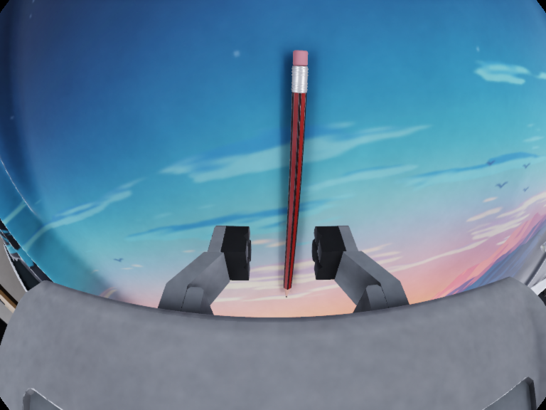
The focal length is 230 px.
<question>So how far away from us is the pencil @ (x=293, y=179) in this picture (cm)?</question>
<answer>12.1 cm</answer>
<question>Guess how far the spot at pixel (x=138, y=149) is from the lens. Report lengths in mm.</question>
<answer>118 mm</answer>
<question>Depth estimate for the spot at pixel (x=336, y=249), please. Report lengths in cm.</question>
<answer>8.3 cm</answer>
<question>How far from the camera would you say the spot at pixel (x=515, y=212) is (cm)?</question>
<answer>13.8 cm</answer>
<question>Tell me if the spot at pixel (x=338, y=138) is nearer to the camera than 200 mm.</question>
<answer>yes</answer>
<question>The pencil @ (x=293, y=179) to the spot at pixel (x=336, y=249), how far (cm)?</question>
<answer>5.1 cm</answer>
